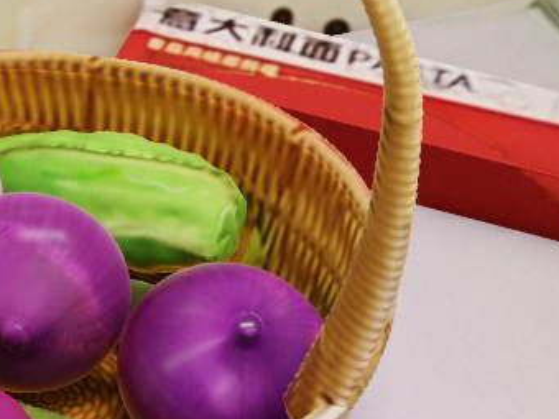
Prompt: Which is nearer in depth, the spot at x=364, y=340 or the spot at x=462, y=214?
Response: the spot at x=364, y=340

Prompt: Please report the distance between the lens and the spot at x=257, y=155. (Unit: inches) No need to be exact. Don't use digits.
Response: thirty-five inches

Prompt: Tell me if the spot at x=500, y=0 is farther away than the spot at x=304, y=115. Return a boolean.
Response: true

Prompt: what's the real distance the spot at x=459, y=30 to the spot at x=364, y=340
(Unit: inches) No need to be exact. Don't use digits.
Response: fifteen inches

